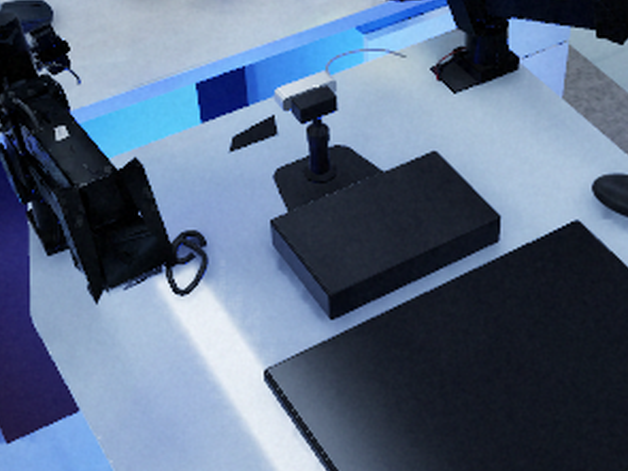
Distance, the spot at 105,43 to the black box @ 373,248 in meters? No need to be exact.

Roughly 0.6 m.

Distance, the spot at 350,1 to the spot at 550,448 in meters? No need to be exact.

Roughly 0.8 m.

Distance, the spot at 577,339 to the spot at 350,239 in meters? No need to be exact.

Roughly 0.3 m.

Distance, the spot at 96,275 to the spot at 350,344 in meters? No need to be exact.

Roughly 0.3 m.

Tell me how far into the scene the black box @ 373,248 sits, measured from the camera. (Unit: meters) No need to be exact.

Roughly 1.3 m.

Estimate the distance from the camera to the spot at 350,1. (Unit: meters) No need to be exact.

Roughly 1.8 m.

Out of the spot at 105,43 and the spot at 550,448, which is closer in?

The spot at 550,448.

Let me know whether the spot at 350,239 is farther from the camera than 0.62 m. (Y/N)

Y.

